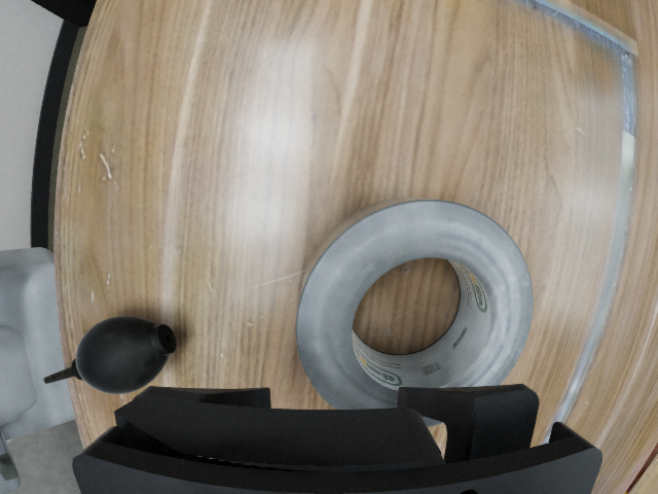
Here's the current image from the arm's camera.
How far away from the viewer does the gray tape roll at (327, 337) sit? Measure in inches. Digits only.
6.9
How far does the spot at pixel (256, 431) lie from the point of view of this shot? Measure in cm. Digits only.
6.2
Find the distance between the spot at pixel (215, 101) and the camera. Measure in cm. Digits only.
20.0
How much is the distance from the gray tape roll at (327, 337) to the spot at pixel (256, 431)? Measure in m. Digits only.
0.113
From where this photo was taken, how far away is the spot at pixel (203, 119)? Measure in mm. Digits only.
202
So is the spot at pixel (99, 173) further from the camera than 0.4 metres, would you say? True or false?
False.
